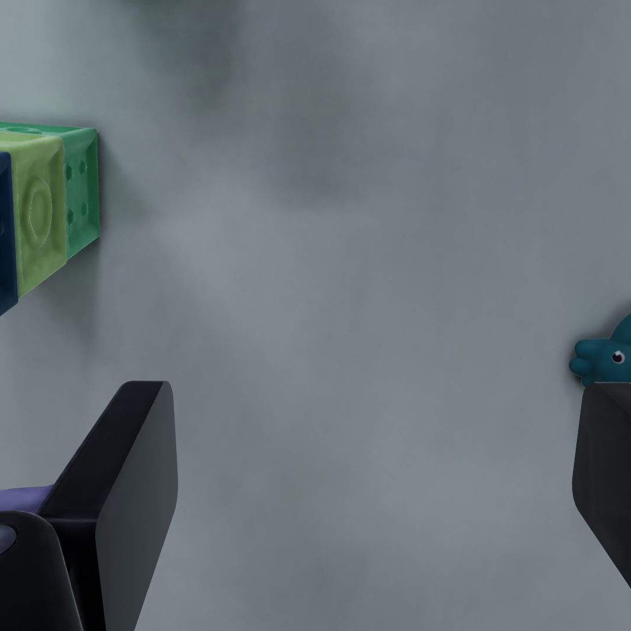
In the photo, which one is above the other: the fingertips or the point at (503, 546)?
The fingertips appear above the point at (503, 546) in the photo.
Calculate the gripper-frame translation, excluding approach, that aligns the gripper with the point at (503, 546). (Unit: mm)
Slide 106 mm right and 204 mm down.
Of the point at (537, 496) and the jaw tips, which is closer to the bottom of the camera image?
The point at (537, 496) is nearer the bottom of the camera image than the jaw tips.
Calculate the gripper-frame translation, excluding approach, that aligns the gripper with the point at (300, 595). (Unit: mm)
Slide 15 mm left and 239 mm down.
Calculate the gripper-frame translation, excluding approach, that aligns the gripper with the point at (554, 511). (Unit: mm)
Slide 134 mm right and 179 mm down.
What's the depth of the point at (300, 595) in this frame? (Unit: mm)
410 mm or so.
